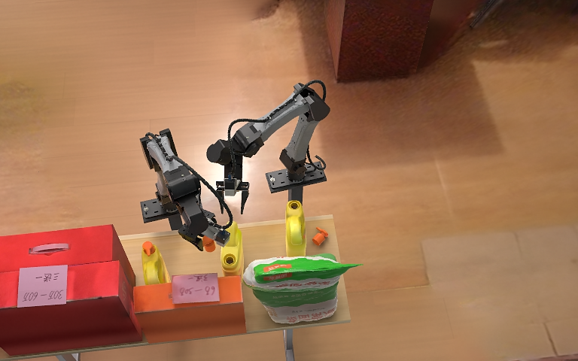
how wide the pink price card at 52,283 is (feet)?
0.4 ft

